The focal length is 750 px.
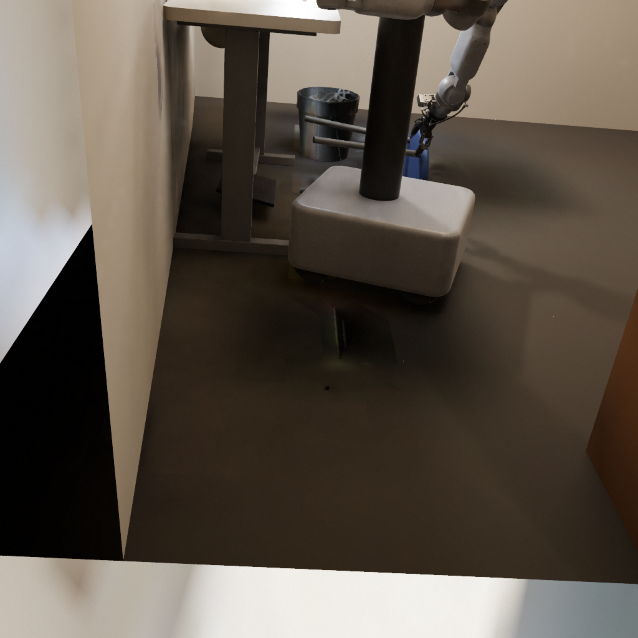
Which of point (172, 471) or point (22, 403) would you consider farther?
point (22, 403)

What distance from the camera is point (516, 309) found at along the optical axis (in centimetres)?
235.4

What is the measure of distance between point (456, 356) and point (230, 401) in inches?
25.82

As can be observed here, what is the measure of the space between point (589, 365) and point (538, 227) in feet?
3.469

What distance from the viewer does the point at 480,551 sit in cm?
144.2

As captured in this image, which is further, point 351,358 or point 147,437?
point 351,358

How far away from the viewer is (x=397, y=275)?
2246 mm

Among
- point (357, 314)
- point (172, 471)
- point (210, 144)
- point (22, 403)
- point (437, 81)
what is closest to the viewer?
point (172, 471)

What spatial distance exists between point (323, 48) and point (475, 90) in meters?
0.941

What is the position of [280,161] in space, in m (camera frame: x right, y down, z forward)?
(-0.178, -0.720, 3.431)

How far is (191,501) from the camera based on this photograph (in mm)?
1497

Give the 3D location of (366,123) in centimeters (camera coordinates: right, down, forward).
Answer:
(26.5, -110.0, 423.8)

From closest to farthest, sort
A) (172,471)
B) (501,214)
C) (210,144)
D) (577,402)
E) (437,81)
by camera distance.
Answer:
(172,471) → (577,402) → (501,214) → (210,144) → (437,81)

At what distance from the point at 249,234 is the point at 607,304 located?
1.199m

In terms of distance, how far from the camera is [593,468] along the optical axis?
5.557ft

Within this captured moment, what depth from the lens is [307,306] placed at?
2.261 meters

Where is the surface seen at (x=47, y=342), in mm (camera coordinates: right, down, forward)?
(-710, 63, 1963)

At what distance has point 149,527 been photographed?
56.15 inches

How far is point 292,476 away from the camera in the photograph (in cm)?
158.5

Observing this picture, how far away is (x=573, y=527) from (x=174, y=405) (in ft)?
3.007

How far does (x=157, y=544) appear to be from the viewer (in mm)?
1391

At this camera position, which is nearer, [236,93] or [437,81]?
[236,93]

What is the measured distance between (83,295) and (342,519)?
44.38 inches
